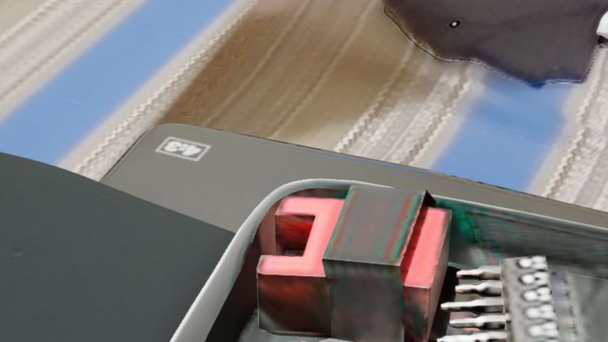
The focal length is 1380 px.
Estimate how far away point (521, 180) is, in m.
0.843
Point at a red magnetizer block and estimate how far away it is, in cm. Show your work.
Location: (299, 228)
Edges: (296, 331), (303, 196)
Apparent size = √((303 - 296)² + (331 - 196)²) = 135 px
Real size ≈ 3.5 cm
Depth = focal length · real size / apparent size = 1380 · 3.5 / 135 = 35.8 cm
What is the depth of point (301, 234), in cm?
35.1
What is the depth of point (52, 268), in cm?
36.9
